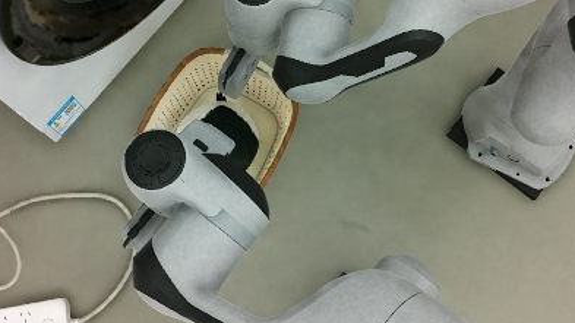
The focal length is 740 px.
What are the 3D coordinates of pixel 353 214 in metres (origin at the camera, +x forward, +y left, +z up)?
(1.404, -0.124, -0.098)

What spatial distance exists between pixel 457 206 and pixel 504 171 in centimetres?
11.0

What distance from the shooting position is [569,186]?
1428 mm

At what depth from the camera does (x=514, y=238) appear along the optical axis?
140.6cm

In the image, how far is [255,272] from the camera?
1.38 m

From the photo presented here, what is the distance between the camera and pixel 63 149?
4.619 feet

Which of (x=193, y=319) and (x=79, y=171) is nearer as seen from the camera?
(x=193, y=319)

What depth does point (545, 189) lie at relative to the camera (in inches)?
56.12

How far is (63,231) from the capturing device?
4.527 feet

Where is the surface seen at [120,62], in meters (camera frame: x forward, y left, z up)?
(1.374, 0.311, 0.185)

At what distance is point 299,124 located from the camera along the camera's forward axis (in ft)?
4.70

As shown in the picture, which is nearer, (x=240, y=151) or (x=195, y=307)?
(x=195, y=307)

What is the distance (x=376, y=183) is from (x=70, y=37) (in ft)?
2.10

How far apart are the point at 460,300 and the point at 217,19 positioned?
2.328 ft

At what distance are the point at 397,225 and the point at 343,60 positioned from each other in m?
0.56

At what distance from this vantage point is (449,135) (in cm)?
142.0

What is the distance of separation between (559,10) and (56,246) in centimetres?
95.3

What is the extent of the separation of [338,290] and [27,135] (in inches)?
35.30

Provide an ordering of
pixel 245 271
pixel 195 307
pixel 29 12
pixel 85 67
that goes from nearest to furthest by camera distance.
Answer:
pixel 195 307 < pixel 29 12 < pixel 85 67 < pixel 245 271

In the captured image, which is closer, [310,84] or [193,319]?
[193,319]

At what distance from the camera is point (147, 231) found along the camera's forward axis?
96.7cm

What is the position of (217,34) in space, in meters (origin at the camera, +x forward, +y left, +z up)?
(1.461, 0.139, 0.252)

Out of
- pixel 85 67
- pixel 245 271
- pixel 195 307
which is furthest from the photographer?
pixel 245 271
